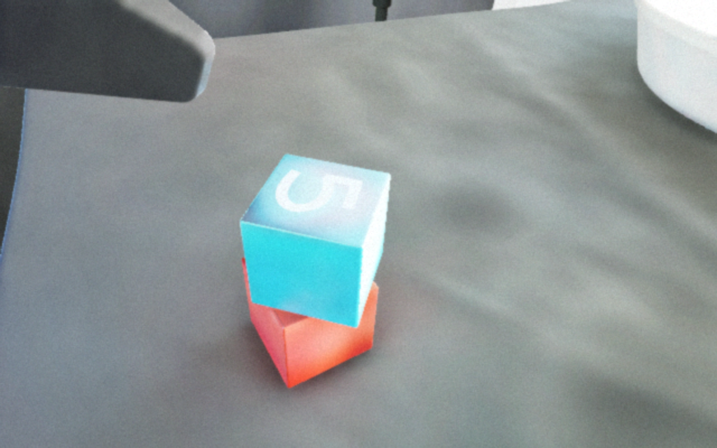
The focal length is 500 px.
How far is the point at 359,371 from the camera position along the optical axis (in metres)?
0.156

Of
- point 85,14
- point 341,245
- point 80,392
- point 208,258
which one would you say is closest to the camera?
point 85,14

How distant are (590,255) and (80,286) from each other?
0.192 metres

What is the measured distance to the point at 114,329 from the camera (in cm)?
16.4

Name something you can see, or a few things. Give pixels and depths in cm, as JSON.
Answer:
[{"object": "cyan block", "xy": [314, 215], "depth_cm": 11.9}]

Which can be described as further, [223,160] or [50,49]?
[223,160]

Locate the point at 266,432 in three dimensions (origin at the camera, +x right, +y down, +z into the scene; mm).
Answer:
(-26, 59, 141)

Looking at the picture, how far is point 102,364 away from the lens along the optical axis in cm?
15.4

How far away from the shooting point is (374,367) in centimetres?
15.8

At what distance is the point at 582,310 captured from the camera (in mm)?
178

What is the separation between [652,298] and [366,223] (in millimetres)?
128

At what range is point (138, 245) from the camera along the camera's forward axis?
7.59 inches

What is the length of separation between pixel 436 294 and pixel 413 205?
5.1cm

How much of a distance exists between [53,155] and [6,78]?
0.183m

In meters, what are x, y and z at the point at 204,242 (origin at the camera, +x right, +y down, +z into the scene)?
(-0.060, 0.007, 0.196)

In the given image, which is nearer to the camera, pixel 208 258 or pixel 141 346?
pixel 141 346

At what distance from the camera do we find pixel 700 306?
7.17 inches

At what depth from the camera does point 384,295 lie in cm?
18.0
